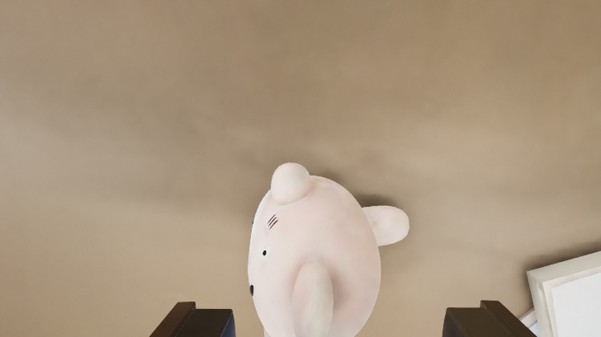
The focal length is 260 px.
> how much left or right till im lined up with the surface at 446,303
Give it in inches.
Right by 3.7 inches.
> I'm trying to aim at the pink plush toy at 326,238 — tell me the sideways and up/down shift. Give it in inches.
Left by 0.1 inches; up by 0.4 inches.
> Compute the distance along the gripper's forward axis from the finger tips to the pink plush toy. Give it in inches.
1.3 inches.
